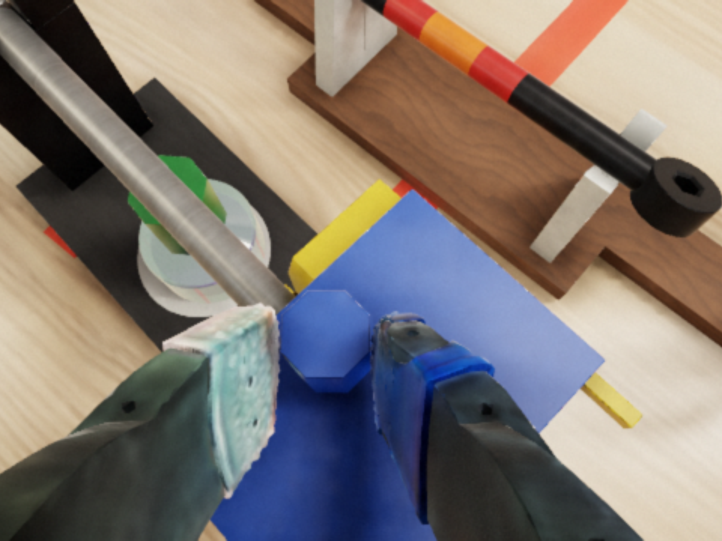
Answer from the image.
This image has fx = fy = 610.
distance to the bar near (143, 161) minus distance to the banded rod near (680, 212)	-1.0 inches
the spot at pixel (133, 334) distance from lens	9.6 inches
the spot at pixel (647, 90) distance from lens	10.8 inches
